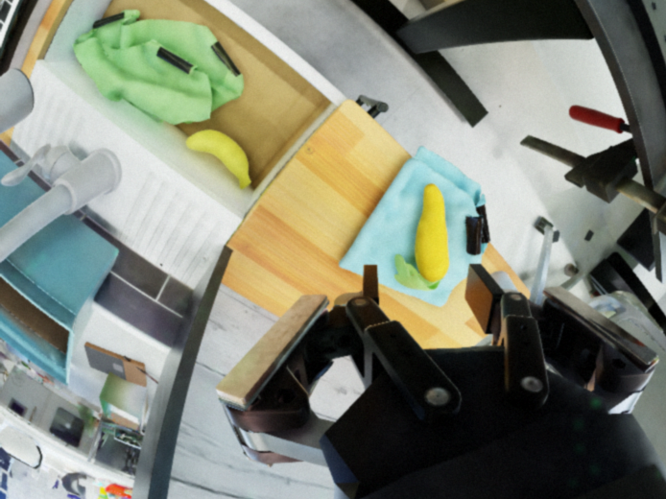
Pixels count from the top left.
Tell the distance of the fingers tips to the yellow squash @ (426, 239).
Answer:
About 5.7 inches.
how much further forward from the gripper tips to the green cloth @ (161, 72)
Answer:
Approximately 6.5 inches.
Relative to the hand, does the yellow banana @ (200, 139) fall on the left or right?
Answer:
Left, as far as I can tell.
From the wrist camera view, is the faucet handle @ (54, 154) on the gripper's left side? True or false?
Answer:
True.
Estimate the distance between the camera and the yellow banana.
Answer:
The camera is 12.2 inches from the yellow banana.
Is 2 inches more than the distance from the fingertips to the spot at (431, 186)? True or false?
Answer:
False.
